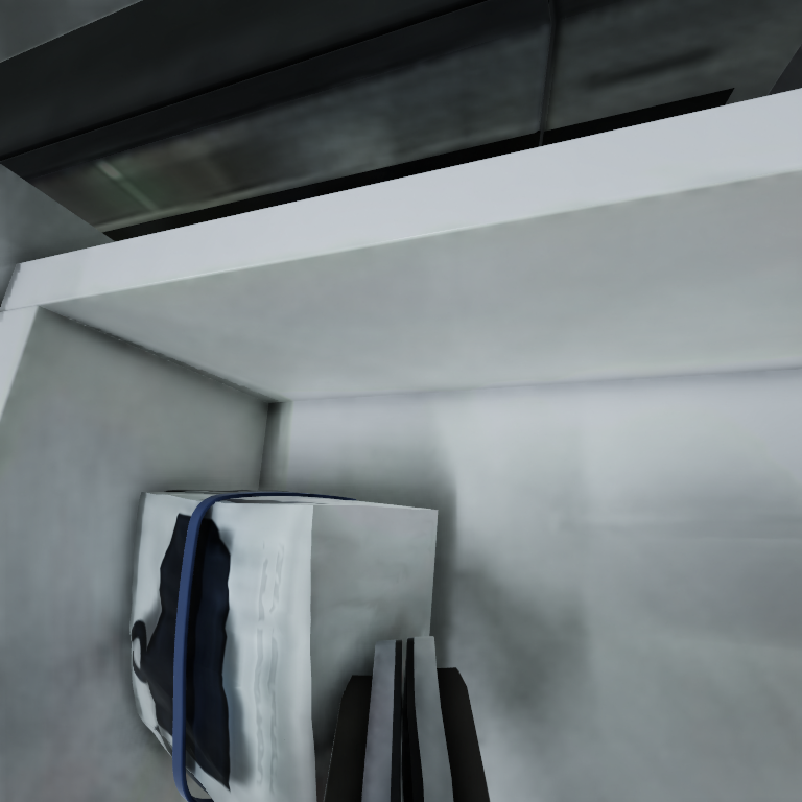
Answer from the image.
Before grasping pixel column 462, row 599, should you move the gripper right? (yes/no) yes
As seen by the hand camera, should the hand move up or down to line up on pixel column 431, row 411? up
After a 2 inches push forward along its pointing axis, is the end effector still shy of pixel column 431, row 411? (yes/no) yes
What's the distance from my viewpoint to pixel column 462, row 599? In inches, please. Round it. 6 inches
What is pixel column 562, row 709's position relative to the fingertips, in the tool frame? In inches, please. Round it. 2 inches to the right, 2 inches down and 1 inch forward
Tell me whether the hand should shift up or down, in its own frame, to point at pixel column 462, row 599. down
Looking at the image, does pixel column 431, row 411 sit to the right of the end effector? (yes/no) yes
